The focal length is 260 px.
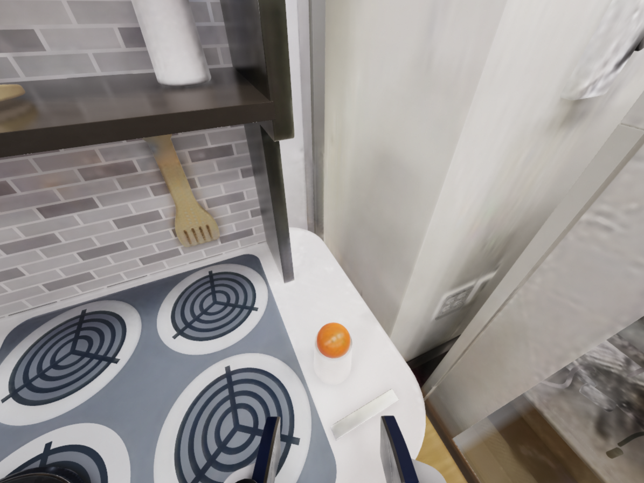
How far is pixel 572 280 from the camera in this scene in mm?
365

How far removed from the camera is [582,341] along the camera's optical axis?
37.5cm

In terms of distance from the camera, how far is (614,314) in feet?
1.092

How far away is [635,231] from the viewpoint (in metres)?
0.294

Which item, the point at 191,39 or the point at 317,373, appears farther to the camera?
the point at 317,373

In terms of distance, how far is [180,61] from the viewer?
0.526ft

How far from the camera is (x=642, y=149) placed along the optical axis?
0.892 ft

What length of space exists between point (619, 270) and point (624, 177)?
0.376 ft

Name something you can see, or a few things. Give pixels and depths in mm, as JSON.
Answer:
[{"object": "white bottle", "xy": [174, 66], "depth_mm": 161}, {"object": "white orange-topped container", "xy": [335, 342], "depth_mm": 197}, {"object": "flat off-white strip", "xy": [378, 402], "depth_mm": 215}, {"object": "wooden utensil", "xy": [197, 232], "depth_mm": 305}]

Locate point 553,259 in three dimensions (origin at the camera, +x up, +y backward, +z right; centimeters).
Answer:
(-2.7, -38.1, 34.4)

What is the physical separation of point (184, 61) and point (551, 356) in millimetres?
613

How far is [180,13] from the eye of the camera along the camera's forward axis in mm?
150

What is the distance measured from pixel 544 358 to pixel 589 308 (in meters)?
0.133

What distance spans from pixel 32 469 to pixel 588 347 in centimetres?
61.7

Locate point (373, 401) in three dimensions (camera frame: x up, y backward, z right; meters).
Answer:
(-0.133, -0.216, 0.042)

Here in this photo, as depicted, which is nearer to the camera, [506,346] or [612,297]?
[612,297]

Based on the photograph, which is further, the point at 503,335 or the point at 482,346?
the point at 482,346

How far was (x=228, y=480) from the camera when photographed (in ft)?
0.343
